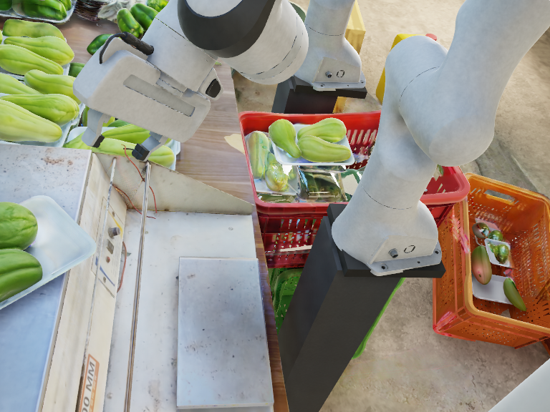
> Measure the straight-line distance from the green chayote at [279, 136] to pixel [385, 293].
Around 0.456 meters
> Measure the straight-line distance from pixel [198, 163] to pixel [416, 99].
Around 0.520 meters
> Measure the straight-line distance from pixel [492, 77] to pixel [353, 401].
Around 1.341 meters
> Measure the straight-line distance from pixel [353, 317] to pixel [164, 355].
Around 0.471 meters
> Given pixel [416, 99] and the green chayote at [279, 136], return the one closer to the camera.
Pixel [416, 99]
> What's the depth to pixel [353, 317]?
Around 1.110 meters
